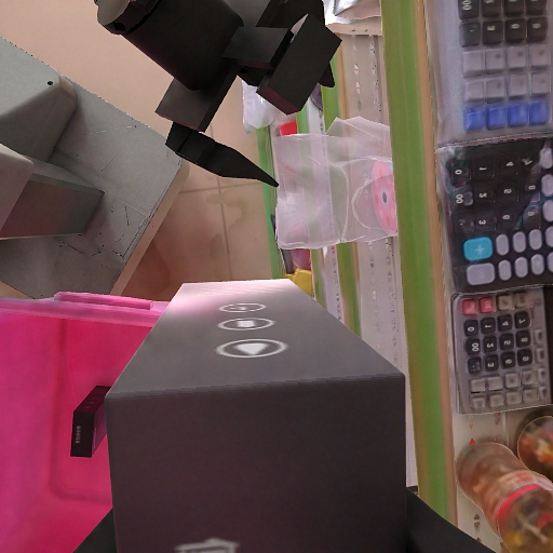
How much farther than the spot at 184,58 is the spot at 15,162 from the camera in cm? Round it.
about 33cm
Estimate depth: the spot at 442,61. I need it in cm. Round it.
about 37cm
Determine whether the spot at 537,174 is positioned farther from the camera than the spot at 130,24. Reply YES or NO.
YES
